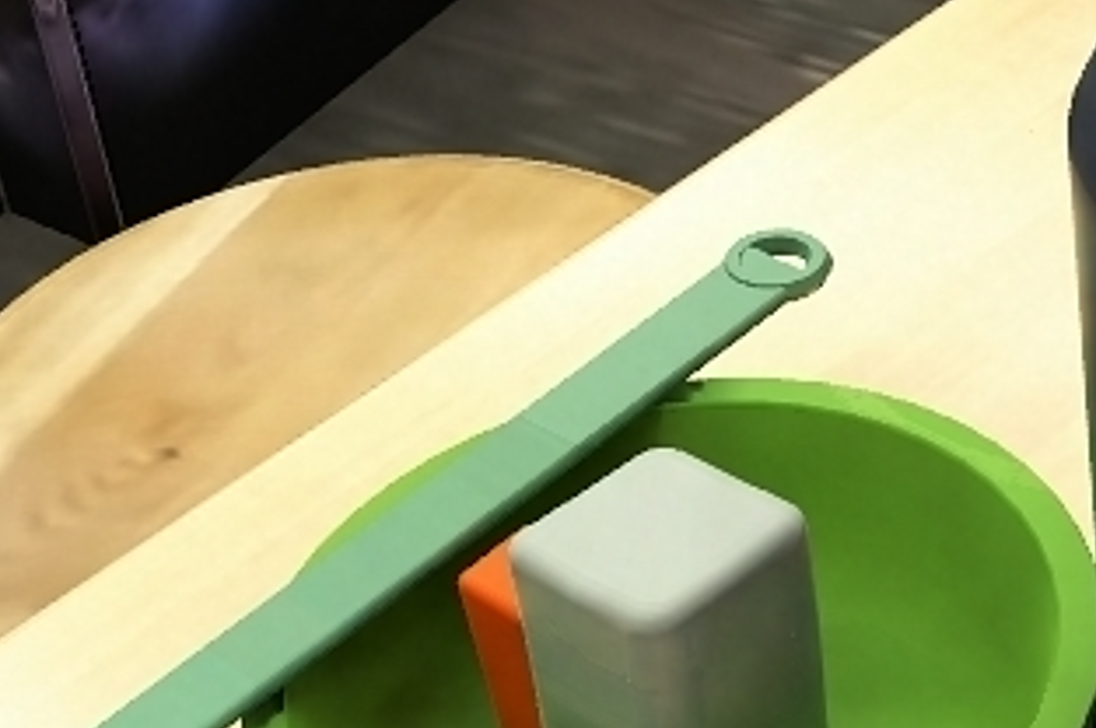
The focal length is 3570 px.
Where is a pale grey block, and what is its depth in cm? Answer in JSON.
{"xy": [681, 600], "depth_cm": 52.3}
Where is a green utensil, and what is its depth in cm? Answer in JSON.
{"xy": [639, 372], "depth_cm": 63.9}
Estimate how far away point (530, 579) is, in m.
0.537
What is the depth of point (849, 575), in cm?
64.0
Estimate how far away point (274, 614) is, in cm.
60.1
